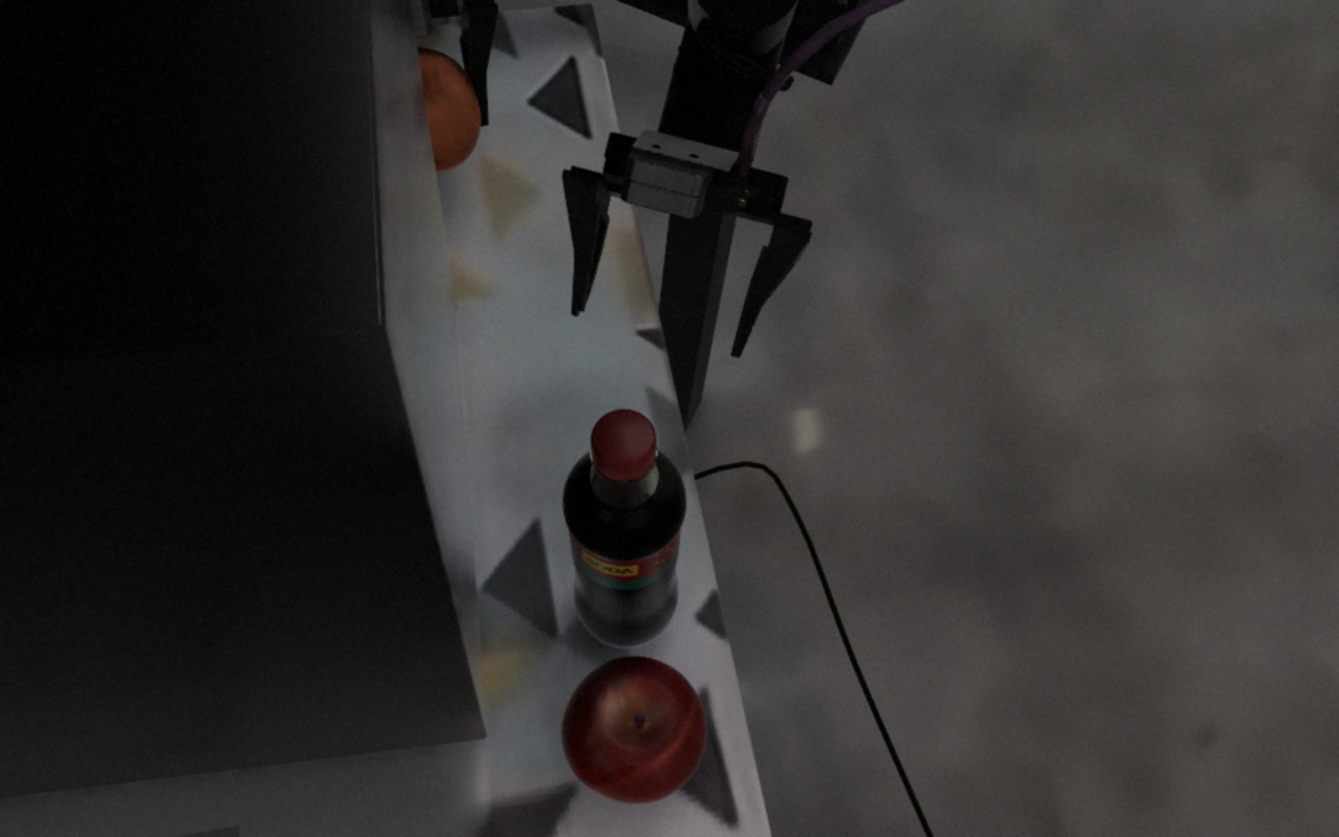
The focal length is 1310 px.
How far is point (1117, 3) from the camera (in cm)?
216.1
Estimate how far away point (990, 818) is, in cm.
155.5
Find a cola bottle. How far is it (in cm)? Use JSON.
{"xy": [637, 590], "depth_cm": 72.0}
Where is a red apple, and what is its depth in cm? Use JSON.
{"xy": [649, 751], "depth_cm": 72.6}
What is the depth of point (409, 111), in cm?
56.6
